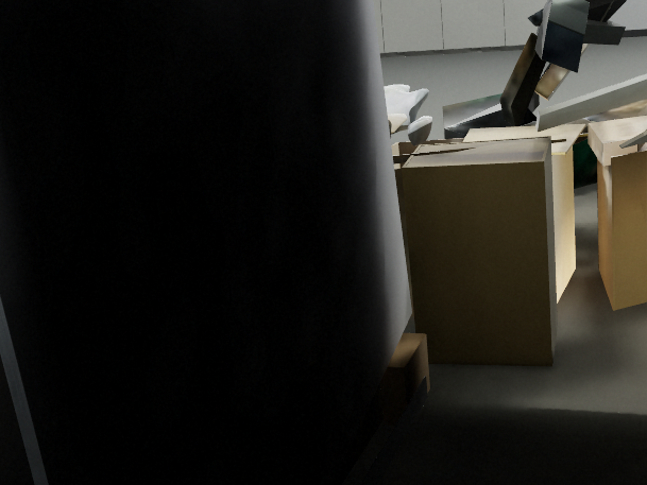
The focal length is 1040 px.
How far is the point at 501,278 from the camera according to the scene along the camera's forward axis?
2263mm

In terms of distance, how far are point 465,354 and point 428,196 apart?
376 mm

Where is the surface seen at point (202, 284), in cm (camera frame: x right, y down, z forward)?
(-14.6, 5.1, 125.2)

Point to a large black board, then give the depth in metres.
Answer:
(221, 59), 1.309 metres

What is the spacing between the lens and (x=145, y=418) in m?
1.11

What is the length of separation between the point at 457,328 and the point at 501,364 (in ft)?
0.42

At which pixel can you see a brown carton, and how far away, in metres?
(503, 310), 2.285 metres

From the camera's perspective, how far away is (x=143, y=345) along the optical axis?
1.11 meters

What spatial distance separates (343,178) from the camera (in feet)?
5.88

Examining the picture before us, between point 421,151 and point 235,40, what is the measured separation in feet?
3.62

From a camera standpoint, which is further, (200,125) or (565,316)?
(565,316)

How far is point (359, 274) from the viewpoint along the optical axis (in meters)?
1.88

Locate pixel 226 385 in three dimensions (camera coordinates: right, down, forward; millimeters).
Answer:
(-123, 182, 1319)

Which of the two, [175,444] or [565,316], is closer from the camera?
[175,444]

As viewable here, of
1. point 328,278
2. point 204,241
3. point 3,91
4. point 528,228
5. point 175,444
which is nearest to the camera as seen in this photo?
point 3,91

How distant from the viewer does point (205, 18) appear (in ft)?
4.15

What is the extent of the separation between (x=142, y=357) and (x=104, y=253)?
5.37 inches

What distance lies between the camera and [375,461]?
6.107 feet

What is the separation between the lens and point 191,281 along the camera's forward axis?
4.015ft
